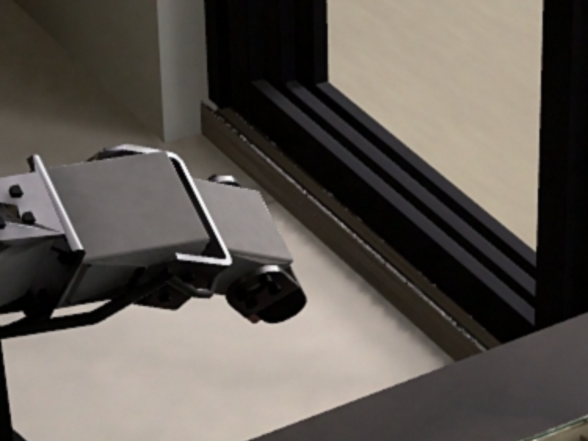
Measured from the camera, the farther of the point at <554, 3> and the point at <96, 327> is the point at <96, 327>.
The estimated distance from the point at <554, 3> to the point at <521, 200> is 0.58 meters.
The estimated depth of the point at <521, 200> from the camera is 2.87 meters.
